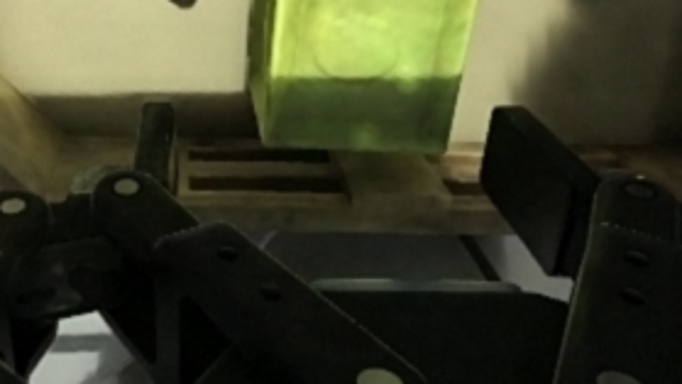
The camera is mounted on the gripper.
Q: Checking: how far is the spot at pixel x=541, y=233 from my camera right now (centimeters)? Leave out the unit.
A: 15.4
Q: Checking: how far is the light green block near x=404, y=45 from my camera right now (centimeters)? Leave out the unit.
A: 19.9
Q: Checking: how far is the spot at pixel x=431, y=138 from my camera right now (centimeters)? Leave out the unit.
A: 21.3
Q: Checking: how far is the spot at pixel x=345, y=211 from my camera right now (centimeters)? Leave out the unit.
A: 22.3
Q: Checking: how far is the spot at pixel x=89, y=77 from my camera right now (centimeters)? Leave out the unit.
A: 23.3
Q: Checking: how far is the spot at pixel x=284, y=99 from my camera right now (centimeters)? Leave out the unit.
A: 19.8
